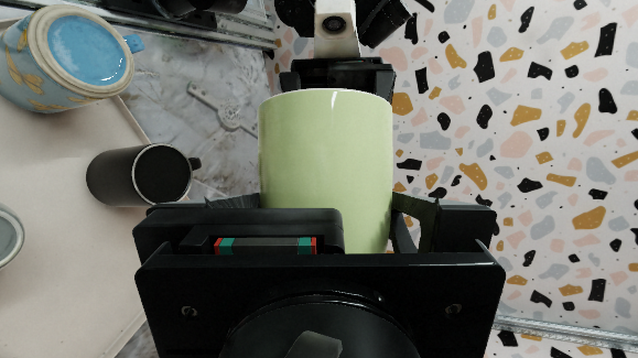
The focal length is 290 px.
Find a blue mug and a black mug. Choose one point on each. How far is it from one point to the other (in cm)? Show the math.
Blue mug: pixel (95, 69), depth ≈ 28.5 cm
Black mug: pixel (170, 169), depth ≈ 37.0 cm
Difference in the image plane ≈ 9.8 cm
Depth difference = 37.0 - 28.5 = 8.5 cm
Distance = √(difference in the image plane² + depth difference²) = √(9.8² + 8.5²) = 13.0 cm
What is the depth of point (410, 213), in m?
0.135
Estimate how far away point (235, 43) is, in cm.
64.7
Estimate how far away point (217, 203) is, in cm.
11.3
